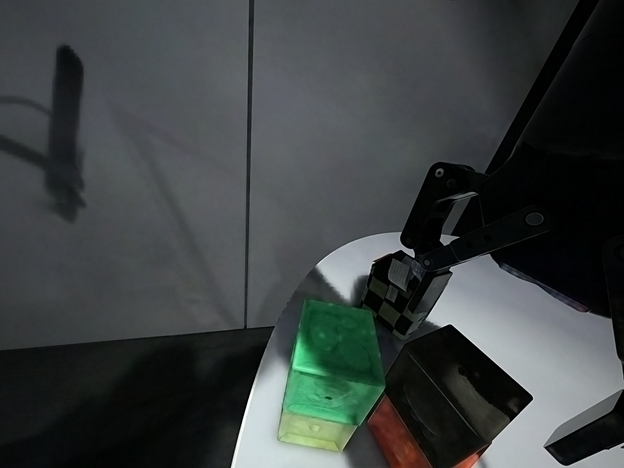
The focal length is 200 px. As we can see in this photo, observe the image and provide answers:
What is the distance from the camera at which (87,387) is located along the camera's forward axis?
74.2cm

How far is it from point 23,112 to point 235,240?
23.21 inches

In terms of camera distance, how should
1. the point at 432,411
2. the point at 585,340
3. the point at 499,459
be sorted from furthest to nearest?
the point at 585,340 > the point at 499,459 > the point at 432,411

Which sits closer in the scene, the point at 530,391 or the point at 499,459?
the point at 499,459

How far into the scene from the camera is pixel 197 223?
28.11 inches

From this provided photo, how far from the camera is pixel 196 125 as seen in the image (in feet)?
1.889

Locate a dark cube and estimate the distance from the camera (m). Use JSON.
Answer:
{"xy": [464, 420], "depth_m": 0.108}

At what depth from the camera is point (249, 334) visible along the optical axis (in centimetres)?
102.2

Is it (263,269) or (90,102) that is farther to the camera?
(263,269)

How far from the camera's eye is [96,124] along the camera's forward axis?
52.8 centimetres

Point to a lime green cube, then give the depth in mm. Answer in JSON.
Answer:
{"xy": [288, 432], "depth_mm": 162}

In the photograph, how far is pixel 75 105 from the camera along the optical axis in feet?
1.649

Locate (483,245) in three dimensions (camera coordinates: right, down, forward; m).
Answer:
(0.085, 0.006, 0.100)

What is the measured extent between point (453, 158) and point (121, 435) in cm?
152.7

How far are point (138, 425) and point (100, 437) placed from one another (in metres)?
0.095

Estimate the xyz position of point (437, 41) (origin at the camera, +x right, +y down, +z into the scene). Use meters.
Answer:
(0.373, -0.576, 0.605)

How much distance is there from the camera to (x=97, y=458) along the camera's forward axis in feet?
1.983

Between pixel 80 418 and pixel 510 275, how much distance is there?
1.350m

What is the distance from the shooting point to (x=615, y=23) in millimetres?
57
